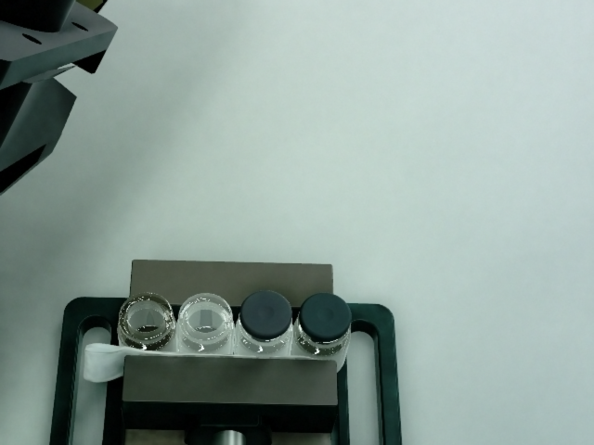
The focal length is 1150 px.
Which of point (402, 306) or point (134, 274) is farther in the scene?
point (402, 306)

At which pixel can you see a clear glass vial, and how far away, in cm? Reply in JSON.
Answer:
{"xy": [158, 325], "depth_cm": 44.0}

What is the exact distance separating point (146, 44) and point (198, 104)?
44mm

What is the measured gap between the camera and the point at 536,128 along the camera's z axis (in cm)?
54.1

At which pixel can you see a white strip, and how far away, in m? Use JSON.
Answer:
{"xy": [96, 354], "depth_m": 0.413}

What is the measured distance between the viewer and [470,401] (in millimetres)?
464

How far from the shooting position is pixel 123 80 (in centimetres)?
54.0

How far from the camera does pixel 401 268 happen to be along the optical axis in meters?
0.495

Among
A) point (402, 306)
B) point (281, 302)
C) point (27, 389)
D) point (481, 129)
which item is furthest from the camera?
point (481, 129)

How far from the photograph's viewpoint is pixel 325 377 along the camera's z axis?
1.367 feet

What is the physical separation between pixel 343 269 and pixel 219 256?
53 mm

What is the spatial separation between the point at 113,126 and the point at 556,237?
0.674 ft

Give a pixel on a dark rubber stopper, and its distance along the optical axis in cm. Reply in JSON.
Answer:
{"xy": [265, 311], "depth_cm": 41.2}

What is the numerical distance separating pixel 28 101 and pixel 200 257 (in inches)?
10.64

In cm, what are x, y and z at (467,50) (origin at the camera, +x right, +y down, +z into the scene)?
(8.4, -8.4, 56.5)

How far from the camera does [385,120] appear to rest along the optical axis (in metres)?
0.538

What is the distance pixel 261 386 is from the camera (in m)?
0.413

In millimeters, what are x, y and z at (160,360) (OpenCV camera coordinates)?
(-49, 50, 416)

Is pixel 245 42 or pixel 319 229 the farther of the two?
pixel 245 42

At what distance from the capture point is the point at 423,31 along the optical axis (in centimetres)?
57.0
